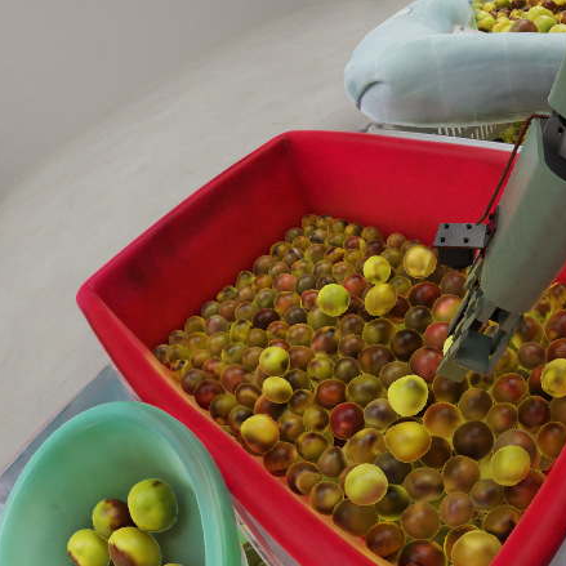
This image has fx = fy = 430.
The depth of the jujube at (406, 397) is 34 centimeters.
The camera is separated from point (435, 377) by 39 centimeters.
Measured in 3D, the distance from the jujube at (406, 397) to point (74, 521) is 33 centimeters.
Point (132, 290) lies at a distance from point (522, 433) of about 46 centimeters.
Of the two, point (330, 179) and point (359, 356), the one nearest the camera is point (359, 356).
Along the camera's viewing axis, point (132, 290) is 53 centimeters out.
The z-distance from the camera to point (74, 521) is 34 centimeters.
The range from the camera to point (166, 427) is 27 centimeters.
